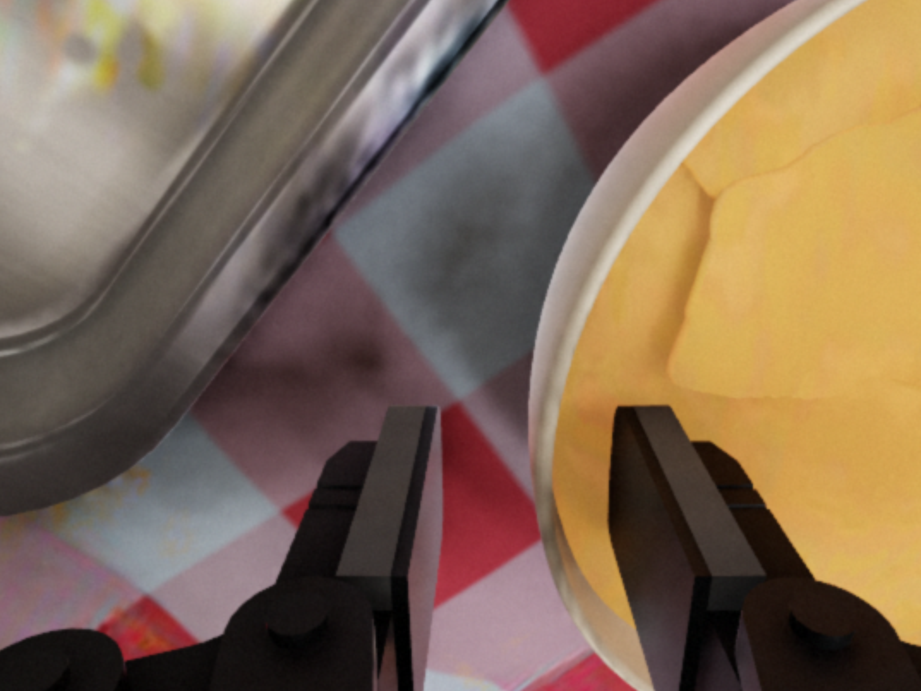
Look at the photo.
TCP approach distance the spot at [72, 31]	0.036 meters
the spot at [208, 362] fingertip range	0.056 meters
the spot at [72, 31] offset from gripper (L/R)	left by 0.068 meters
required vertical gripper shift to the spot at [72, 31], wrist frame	up by 0.057 meters
